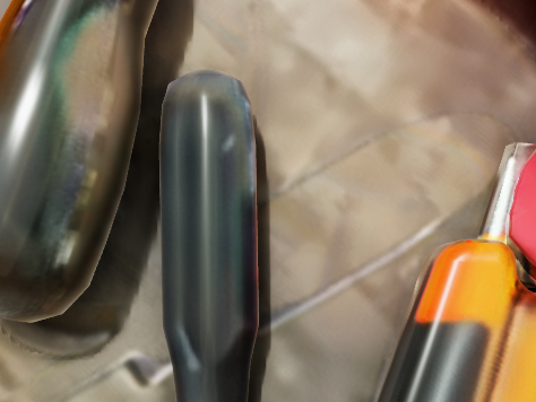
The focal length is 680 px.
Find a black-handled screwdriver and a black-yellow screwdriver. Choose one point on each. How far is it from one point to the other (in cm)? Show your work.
Black-handled screwdriver: at (217, 254), depth ≈ 13.5 cm
Black-yellow screwdriver: at (74, 141), depth ≈ 12.4 cm
Gap across the image ≈ 3.3 cm
Depth gap = 13.5 − 12.4 = 1.1 cm
Total distance = √(gap across the image² + depth gap²) = √(3.3² + 1.1²) = 3.5 cm
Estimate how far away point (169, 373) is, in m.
0.15
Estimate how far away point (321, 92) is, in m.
0.16
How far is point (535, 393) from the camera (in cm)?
13.6
